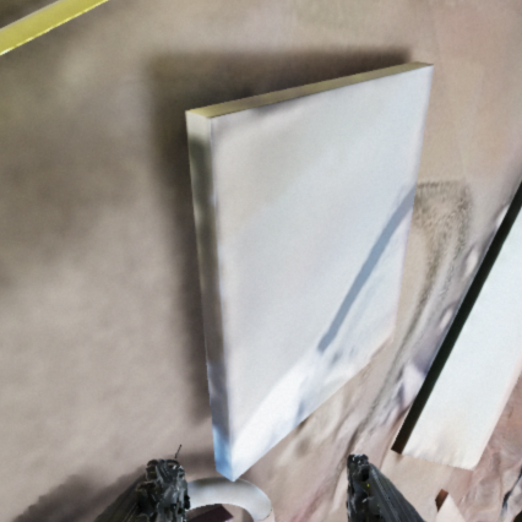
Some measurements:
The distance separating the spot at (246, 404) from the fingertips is 0.067 m.
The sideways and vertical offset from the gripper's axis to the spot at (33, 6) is 0.045 m left and 0.076 m up.
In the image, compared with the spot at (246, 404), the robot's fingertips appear lower.
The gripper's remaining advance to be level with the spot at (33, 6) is 0.052 m.
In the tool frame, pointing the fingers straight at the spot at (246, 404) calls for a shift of 0.008 m left and 0.028 m down.
